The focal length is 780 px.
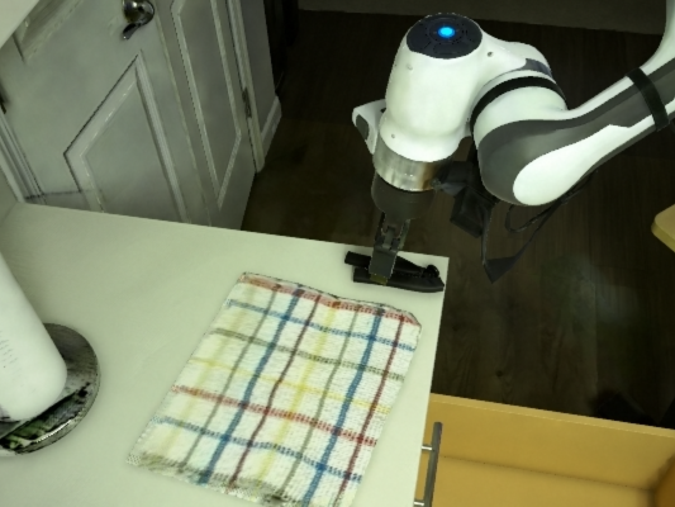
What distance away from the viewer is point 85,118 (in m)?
1.353

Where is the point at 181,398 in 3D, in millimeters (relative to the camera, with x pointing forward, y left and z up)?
(915, 182, -170)

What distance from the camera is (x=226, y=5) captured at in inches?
78.89

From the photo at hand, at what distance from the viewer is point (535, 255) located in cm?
221.9

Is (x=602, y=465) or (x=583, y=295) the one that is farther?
(x=583, y=295)

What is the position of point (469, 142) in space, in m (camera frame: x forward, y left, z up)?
(2.542, -0.434, 0.365)

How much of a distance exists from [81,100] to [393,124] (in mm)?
740

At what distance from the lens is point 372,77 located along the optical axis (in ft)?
9.136

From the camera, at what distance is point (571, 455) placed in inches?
48.63

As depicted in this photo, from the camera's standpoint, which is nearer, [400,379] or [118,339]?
[400,379]

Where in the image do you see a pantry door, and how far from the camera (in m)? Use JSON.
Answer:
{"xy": [185, 28], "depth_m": 1.691}

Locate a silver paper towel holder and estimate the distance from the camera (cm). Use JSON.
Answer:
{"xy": [82, 358], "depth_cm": 94.0}

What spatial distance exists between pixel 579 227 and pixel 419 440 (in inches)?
61.85

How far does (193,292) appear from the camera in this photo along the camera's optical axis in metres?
1.021

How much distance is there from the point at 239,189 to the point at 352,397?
4.700 feet

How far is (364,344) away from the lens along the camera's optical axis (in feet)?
3.125

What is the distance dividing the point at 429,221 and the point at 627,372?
71.2 centimetres

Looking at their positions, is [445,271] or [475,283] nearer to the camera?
[445,271]

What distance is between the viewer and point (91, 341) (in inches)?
38.45
